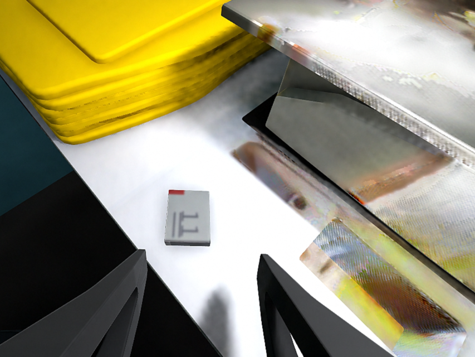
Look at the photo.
To line the gripper up with the spot at pixel 128,61, it should move 4.8 centimetres left and 7.7 centimetres up.
The sideways and vertical offset from the gripper's axis to the spot at pixel 139,72 is 4.2 centimetres left and 7.0 centimetres up.
The approach-axis offset between the TCP and the spot at pixel 139,72 is 9.2 centimetres.
Lining up the fingers on the spot at pixel 365,177 means moving them 9.2 centimetres right and 1.8 centimetres up.
The lateral move that lines the hand up with the small grey block at pixel 181,218 is 1.4 centimetres left.
